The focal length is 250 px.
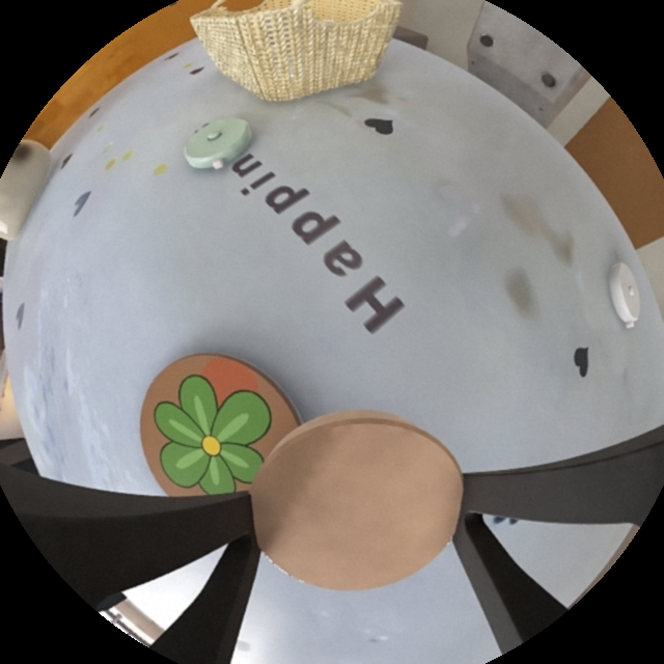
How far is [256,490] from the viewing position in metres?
0.050

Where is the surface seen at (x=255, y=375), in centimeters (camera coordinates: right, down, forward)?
(-3.5, 2.0, 10.9)

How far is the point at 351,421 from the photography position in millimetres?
53

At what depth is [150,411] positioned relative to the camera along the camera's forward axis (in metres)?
0.106

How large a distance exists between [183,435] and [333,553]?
3.76 inches

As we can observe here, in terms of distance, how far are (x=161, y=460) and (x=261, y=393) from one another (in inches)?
2.93

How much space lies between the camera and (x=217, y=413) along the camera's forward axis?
107mm

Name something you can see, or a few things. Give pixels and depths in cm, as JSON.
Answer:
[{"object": "round tan disc", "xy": [305, 496], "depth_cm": 5.0}, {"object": "green tape measure", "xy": [224, 144], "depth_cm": 12.5}, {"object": "yellow woven basket", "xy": [248, 60], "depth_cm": 9.7}, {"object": "white tape measure", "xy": [612, 283], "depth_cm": 12.1}]

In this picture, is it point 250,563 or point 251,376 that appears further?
point 251,376

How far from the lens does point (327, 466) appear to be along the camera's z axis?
0.051 m

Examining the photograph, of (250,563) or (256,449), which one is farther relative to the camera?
(256,449)

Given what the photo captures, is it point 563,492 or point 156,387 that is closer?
point 563,492

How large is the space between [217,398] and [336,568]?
0.089 m

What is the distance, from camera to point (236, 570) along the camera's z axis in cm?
3.6

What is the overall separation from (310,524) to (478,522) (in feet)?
0.141

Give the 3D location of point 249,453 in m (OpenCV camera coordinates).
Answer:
(-0.039, 0.057, 0.104)

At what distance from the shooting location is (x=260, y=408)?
107 millimetres

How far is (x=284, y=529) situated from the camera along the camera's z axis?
0.048 m
